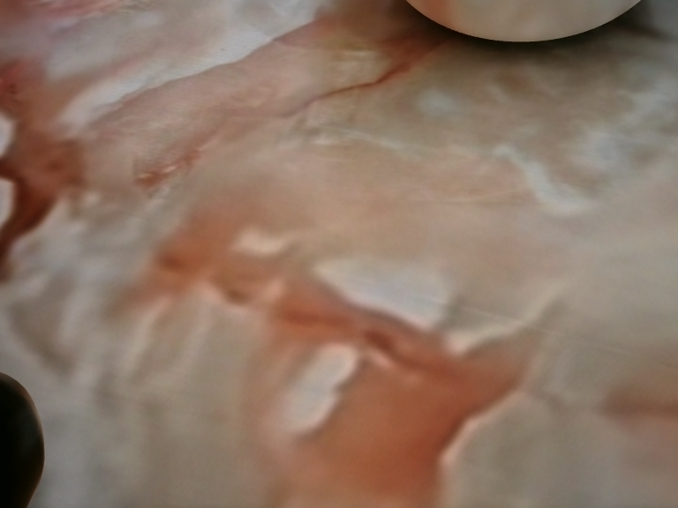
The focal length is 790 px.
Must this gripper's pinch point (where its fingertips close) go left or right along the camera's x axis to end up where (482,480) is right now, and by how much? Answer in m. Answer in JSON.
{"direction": "right", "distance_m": 0.023}

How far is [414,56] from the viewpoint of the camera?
24.4 cm

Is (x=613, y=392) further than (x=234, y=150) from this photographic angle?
No

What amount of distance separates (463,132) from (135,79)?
0.106 metres

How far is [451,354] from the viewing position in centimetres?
17.8

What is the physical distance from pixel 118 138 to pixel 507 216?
11.6cm

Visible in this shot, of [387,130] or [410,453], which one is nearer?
[410,453]

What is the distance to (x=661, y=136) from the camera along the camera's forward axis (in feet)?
0.699

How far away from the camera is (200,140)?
229 millimetres

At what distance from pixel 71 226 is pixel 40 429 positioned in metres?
0.141

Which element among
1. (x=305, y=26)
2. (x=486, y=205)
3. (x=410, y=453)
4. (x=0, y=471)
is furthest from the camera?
(x=305, y=26)

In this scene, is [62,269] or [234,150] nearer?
[62,269]

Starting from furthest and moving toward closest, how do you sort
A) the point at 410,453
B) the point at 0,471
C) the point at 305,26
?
the point at 305,26 > the point at 410,453 > the point at 0,471

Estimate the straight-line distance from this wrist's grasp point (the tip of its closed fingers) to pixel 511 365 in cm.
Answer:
9.6

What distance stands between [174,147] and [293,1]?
7.5 centimetres

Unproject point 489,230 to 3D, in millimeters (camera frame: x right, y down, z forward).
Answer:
(38, -6, 198)

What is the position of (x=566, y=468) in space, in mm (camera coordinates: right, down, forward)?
(46, 43, 159)

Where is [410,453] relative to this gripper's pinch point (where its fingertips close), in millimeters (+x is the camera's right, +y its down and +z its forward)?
(9, 25, 80)

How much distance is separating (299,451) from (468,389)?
39 mm

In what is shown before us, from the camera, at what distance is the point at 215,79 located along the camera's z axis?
0.246 metres

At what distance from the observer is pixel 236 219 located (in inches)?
8.23

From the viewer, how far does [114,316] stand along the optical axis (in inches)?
7.61

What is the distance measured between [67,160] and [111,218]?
3.0 cm

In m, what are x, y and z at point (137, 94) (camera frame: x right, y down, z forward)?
(-0.063, -0.050, 0.245)

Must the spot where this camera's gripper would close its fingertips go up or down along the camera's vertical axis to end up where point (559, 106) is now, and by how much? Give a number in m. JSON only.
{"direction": "up", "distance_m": 0.059}

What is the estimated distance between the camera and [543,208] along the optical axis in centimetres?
20.1

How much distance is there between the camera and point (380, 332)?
18.3cm
